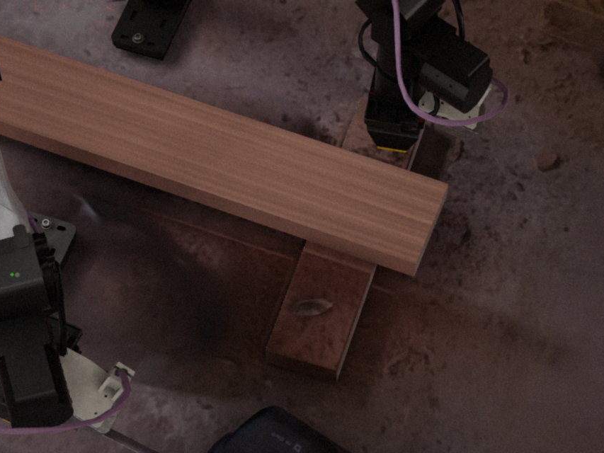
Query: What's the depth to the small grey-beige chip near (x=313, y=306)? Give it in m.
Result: Approximately 1.78 m.
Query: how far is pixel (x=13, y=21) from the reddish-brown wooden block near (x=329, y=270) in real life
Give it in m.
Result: Approximately 0.55 m.
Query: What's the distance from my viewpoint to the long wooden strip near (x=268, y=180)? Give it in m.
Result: Approximately 1.83 m.
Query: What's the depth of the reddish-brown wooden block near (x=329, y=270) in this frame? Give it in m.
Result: Approximately 1.81 m.
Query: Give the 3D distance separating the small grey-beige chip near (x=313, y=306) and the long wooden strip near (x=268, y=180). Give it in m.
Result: Approximately 0.16 m.
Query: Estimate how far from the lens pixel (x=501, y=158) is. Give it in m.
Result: Approximately 1.92 m.
